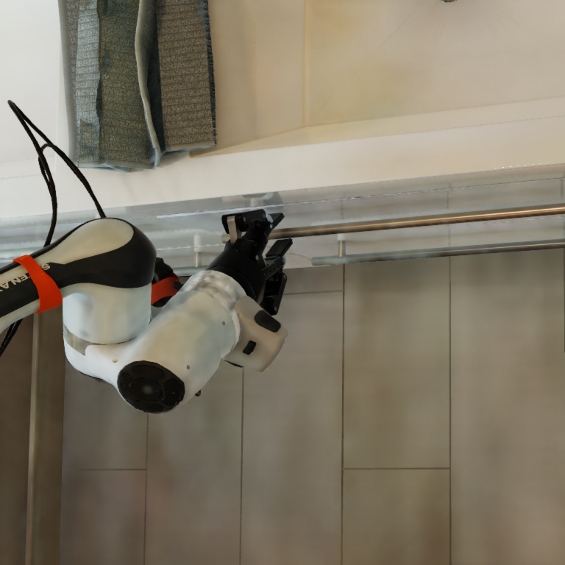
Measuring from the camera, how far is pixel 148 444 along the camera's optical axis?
2968 mm

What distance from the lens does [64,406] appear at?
3071 mm

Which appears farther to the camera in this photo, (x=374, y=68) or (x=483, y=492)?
(x=483, y=492)

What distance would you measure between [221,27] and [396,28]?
8.28 inches

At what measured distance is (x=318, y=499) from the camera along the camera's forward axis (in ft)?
9.140

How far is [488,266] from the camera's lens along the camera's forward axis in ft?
8.827

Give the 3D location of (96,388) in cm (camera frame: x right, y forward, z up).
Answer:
(-34.4, 304.0, -19.7)

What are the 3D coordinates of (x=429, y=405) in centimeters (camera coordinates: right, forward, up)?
(24.2, 271.0, -20.3)

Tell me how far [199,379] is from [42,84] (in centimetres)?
65.4

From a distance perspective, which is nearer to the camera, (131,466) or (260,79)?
(260,79)

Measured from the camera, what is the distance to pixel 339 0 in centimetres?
200.3

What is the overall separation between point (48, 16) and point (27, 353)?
3.066 feet

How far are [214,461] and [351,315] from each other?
1.196 ft

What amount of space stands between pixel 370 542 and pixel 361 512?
0.052 meters

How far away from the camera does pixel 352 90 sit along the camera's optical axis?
197.6 cm

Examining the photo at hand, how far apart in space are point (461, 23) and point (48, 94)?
0.598 meters

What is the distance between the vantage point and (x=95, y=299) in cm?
171.5

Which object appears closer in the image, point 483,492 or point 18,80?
point 18,80

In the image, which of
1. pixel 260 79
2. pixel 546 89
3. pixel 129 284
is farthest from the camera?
pixel 260 79

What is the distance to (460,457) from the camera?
267.0 centimetres

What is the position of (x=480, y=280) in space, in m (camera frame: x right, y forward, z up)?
(0.325, 2.694, 0.003)

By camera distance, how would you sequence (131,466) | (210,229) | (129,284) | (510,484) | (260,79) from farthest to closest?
(131,466), (510,484), (210,229), (260,79), (129,284)

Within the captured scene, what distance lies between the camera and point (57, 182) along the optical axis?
2.016 metres
